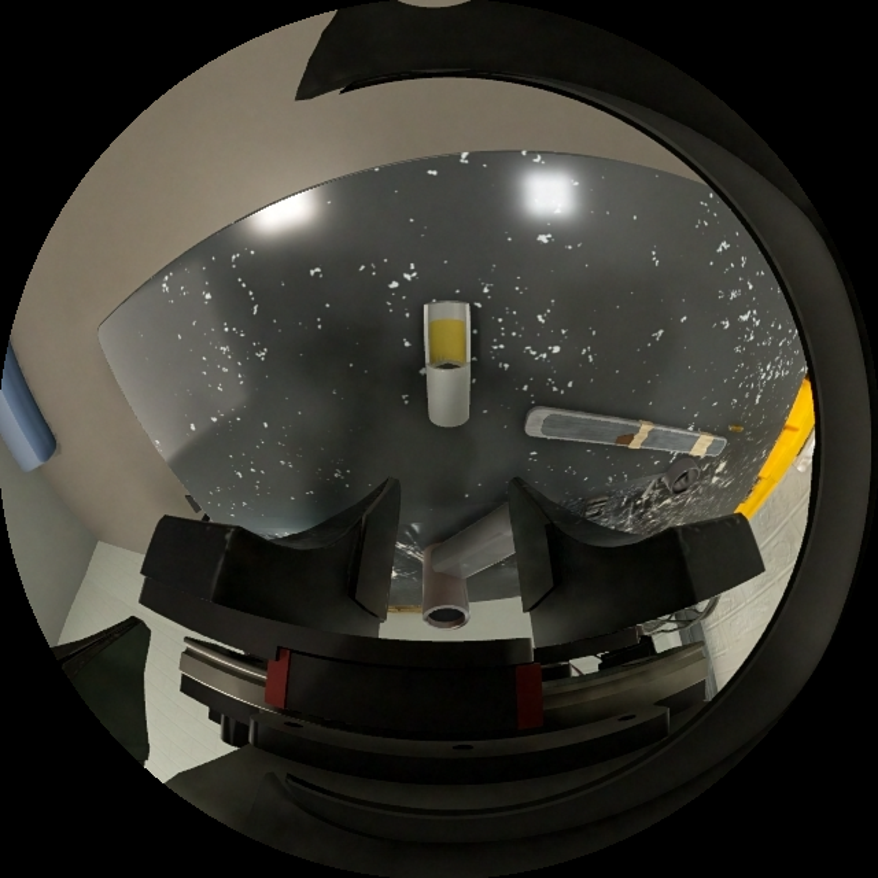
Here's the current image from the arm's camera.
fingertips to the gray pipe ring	19.9 cm
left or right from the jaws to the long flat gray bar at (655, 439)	Right
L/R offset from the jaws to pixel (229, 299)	Left 11.9 cm
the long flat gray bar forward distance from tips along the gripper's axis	3.7 cm
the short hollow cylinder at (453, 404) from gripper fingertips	3.4 cm
